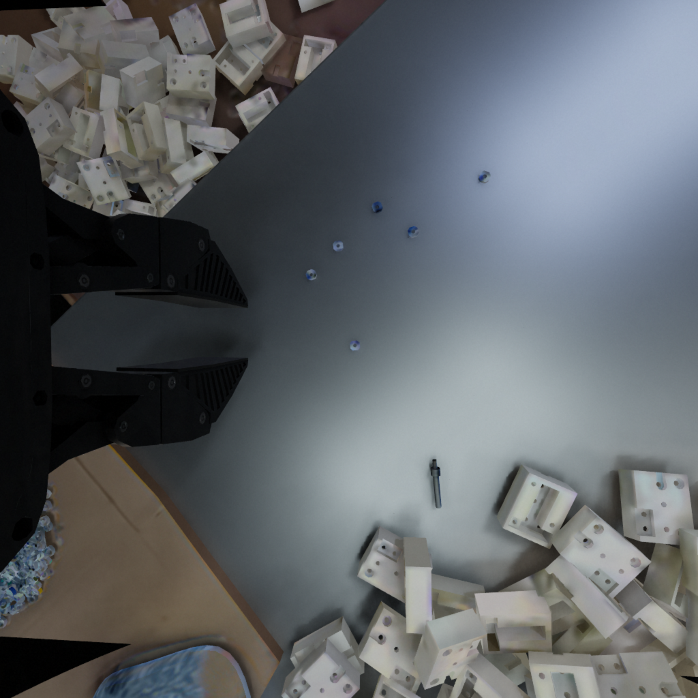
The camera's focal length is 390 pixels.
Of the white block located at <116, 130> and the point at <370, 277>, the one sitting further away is the white block located at <116, 130>.
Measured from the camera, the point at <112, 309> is 25 centimetres away.
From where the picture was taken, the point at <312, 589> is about 24 centimetres away.
